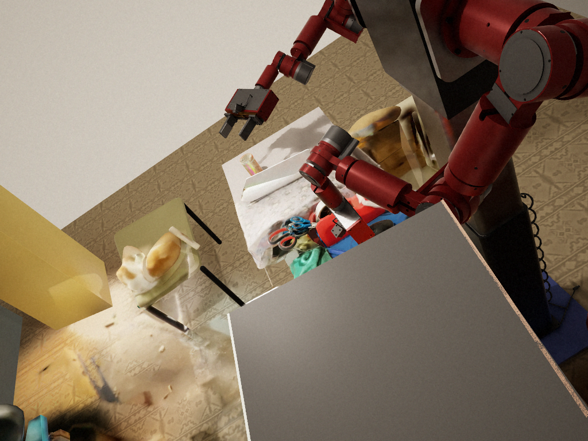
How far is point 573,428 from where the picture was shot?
1.175ft

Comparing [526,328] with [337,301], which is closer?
[526,328]

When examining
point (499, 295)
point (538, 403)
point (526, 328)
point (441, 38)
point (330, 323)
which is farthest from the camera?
point (441, 38)

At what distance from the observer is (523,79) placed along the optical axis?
657mm

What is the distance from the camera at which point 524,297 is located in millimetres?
1695

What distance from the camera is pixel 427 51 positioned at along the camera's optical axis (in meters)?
0.903

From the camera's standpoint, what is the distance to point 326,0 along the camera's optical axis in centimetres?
154.0

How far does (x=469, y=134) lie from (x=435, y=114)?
392 mm

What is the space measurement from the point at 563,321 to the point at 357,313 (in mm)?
1738

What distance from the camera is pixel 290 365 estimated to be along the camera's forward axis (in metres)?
0.501

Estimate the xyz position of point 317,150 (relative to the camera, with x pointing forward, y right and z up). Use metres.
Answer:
(0.980, 0.048, 0.140)

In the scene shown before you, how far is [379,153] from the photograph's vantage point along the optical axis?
183.7 centimetres

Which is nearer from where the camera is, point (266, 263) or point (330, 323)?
point (330, 323)

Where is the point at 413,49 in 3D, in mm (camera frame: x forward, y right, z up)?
(951, 234, 333)

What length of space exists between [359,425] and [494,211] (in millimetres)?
1077

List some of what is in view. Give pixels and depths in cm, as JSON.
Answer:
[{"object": "flat white panel", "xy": [266, 180], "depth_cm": 140.9}]

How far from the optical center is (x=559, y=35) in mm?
620

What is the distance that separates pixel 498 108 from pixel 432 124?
19.18 inches
